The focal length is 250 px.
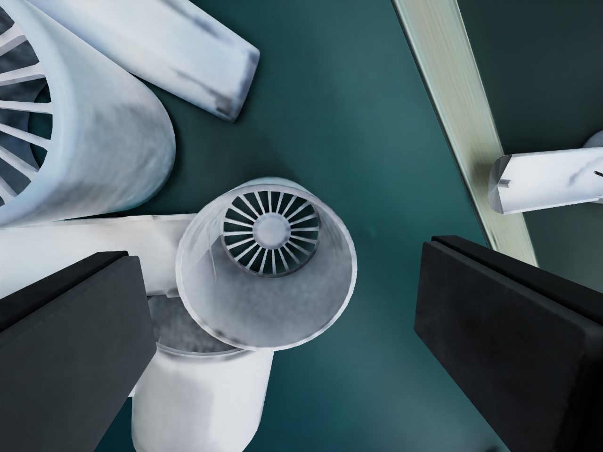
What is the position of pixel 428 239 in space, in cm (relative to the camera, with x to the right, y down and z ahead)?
(8.5, 0.9, 16.9)

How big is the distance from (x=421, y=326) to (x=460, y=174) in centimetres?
13.3

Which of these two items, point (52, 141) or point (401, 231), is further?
point (401, 231)

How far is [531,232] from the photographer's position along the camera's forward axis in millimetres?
200

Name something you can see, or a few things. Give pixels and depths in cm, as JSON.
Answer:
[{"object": "white fan", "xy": [549, 185], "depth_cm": 16.2}]

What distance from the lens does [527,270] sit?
4.5 centimetres

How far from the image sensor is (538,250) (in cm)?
20.8

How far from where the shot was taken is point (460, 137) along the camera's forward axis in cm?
15.6

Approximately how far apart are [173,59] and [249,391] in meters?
0.126

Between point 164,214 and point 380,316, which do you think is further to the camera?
point 380,316

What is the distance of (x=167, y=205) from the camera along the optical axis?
11.9 cm

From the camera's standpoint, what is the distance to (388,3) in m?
0.126

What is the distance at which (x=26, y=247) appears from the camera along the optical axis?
0.101m

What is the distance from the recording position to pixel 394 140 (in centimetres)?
14.5

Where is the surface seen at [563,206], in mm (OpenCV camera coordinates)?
(210, -16, 204)

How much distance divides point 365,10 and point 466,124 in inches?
3.47

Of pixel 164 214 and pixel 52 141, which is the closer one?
pixel 52 141

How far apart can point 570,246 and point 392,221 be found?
0.188 meters
